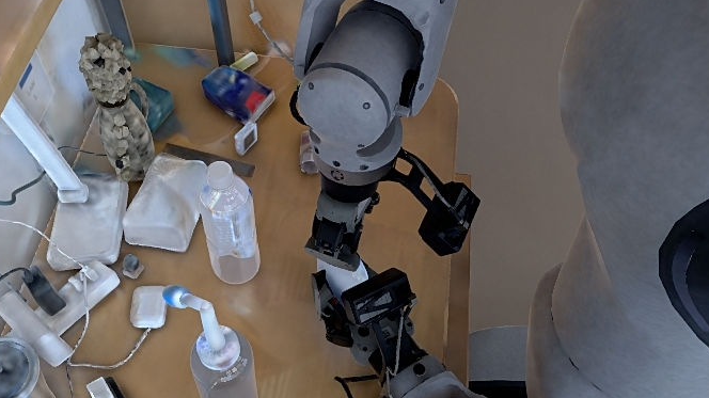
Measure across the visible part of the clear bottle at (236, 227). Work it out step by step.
Real size ≈ 6.1 cm
Endpoints: (206, 234), (254, 224)
Size in pixels = sqrt((254 - 206)^2 + (234 - 224)^2) = 49 px
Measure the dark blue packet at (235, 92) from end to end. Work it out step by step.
Real size ≈ 10.8 cm
Endpoints: (207, 75), (264, 110)
Size in pixels = sqrt((264 - 207)^2 + (110 - 75)^2) = 67 px
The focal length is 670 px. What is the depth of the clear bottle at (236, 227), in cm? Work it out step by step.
Distance = focal length * real size / size in pixels = 670 * 6.1 / 49 = 83.4 cm
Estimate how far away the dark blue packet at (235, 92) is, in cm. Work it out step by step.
Distance = focal length * real size / size in pixels = 670 * 10.8 / 67 = 108.0 cm
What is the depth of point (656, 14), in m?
0.370
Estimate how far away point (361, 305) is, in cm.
66.0
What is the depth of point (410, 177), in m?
0.608
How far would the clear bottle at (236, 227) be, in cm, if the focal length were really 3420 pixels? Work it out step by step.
Distance = focal length * real size / size in pixels = 3420 * 6.1 / 49 = 425.8 cm
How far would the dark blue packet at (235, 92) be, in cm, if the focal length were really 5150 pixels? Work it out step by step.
Distance = focal length * real size / size in pixels = 5150 * 10.8 / 67 = 830.1 cm
